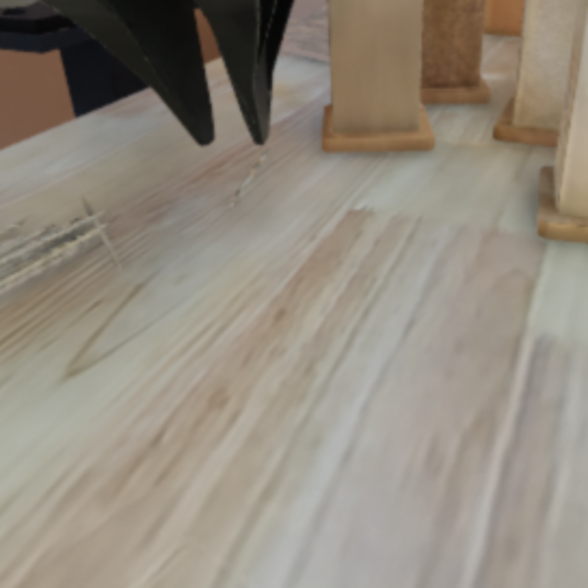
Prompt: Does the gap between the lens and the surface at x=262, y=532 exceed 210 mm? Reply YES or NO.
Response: NO

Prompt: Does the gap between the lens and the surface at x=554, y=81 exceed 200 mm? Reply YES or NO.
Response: YES

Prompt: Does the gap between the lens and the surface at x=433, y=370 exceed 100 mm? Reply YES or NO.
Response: YES

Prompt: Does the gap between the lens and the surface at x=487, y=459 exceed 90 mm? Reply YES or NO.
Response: YES

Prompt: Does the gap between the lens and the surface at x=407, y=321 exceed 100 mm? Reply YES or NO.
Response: YES

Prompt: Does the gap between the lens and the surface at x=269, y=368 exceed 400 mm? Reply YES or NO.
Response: NO

